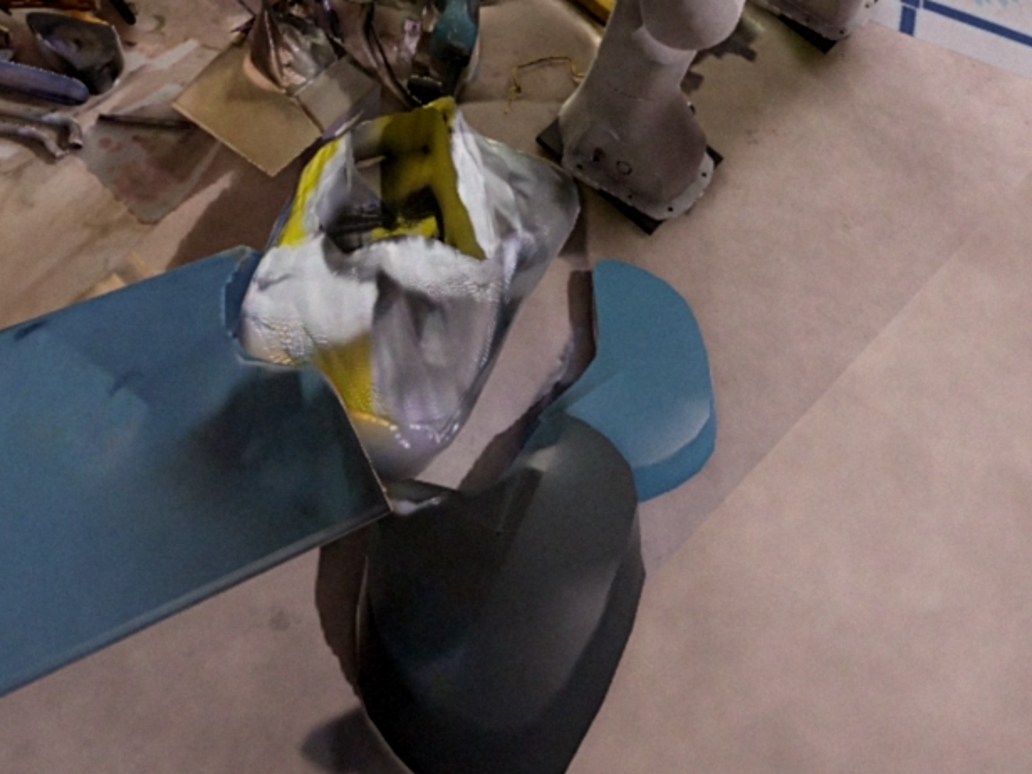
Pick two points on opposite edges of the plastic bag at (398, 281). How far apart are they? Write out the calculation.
Actual size ≈ 27.8 cm
Edges: (278, 216), (506, 340)
Size in the image = √((506 - 278)² + (340 - 216)²) = 260 px
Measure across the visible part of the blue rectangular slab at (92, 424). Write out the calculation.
Actual size ≈ 32.6 cm
Edges: (41, 315), (180, 612)
Size in the image = √((180 - 41)² + (612 - 315)²) = 328 px
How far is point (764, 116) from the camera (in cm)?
128.4
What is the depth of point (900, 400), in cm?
112.7
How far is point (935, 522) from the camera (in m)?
1.06
